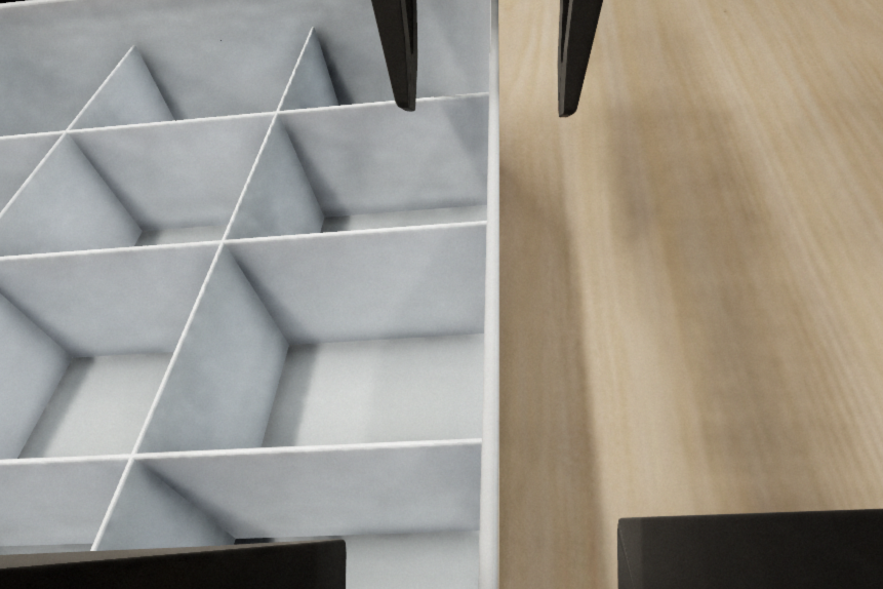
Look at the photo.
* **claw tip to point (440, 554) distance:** 2.9 inches
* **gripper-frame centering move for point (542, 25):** 1.1 inches right and 7.5 inches up
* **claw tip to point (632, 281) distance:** 5.6 inches
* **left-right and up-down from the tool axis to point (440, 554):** 0.5 inches left and 1.0 inches down
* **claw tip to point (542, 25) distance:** 12.5 inches
